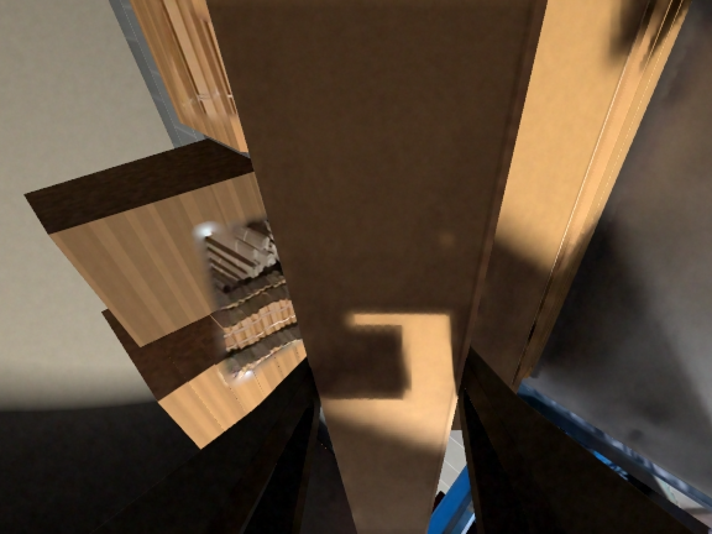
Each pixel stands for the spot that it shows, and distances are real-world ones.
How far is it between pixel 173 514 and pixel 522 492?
0.06m

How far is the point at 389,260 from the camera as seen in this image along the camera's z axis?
74 millimetres

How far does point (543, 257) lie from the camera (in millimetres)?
186

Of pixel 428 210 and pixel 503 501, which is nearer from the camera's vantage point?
pixel 428 210

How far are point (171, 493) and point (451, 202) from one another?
7.0 centimetres

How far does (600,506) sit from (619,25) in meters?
0.15

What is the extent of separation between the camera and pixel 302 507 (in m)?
0.10

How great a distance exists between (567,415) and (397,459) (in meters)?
0.47

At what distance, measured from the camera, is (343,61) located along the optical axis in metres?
0.05

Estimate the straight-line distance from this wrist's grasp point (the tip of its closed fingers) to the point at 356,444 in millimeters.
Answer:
42

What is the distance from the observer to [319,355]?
0.10 metres

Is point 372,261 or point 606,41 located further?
point 606,41

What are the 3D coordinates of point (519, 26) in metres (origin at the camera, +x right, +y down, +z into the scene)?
(0.022, -0.033, 0.045)

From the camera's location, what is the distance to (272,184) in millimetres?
66

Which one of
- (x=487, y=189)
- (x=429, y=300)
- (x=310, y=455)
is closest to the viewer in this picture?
(x=487, y=189)

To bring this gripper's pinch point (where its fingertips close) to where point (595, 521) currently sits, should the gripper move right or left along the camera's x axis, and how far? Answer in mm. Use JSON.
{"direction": "right", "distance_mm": 22}

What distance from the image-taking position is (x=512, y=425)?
68 millimetres

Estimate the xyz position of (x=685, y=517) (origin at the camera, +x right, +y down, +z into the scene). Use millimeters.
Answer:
(780, 595, 746)

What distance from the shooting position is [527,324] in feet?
0.73

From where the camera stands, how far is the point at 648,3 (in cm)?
11.3

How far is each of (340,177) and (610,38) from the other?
0.13 meters

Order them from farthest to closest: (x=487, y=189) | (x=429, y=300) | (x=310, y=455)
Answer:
1. (x=310, y=455)
2. (x=429, y=300)
3. (x=487, y=189)

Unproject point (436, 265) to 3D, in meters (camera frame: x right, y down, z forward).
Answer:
(0.018, 0.000, 0.074)

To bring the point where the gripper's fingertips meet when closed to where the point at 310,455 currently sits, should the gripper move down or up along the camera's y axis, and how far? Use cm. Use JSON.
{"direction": "down", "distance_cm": 2.5}

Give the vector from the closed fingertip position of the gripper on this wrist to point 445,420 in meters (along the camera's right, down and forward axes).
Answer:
(0.020, 0.022, 0.001)

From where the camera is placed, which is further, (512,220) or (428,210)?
(512,220)
